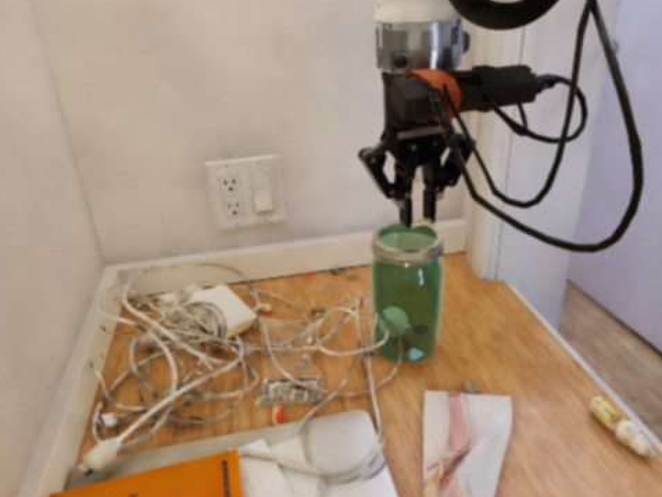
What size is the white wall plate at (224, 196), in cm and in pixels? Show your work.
True size ≈ 11.0 cm
Edge pixels: (209, 196), (281, 186)
Size in pixels = √((281 - 209)² + (196 - 186)²) = 73 px
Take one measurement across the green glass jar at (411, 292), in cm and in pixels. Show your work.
True size ≈ 9.0 cm
Edge pixels: (369, 292), (442, 292)
Size in pixels = 442 - 369 = 73 px
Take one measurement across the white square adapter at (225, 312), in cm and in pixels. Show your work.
True size ≈ 7.8 cm
Edge pixels: (203, 290), (243, 330)
Size in pixels = √((243 - 203)² + (330 - 290)²) = 57 px
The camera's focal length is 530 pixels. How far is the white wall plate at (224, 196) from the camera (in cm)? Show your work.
Distance = focal length · true size / size in pixels = 530 · 11.0 / 73 = 79.9 cm
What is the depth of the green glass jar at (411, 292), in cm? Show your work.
Distance = focal length · true size / size in pixels = 530 · 9.0 / 73 = 65.3 cm
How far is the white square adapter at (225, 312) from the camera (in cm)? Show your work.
Distance = focal length · true size / size in pixels = 530 · 7.8 / 57 = 72.5 cm
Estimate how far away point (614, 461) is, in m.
0.551
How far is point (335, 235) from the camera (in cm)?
90.3
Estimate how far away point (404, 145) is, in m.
0.577
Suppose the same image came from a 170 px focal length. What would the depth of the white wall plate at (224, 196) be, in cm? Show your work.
Distance = focal length · true size / size in pixels = 170 · 11.0 / 73 = 25.6 cm
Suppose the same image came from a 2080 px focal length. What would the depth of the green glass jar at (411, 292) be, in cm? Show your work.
Distance = focal length · true size / size in pixels = 2080 · 9.0 / 73 = 256.4 cm
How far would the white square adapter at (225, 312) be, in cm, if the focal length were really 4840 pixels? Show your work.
Distance = focal length · true size / size in pixels = 4840 · 7.8 / 57 = 662.3 cm
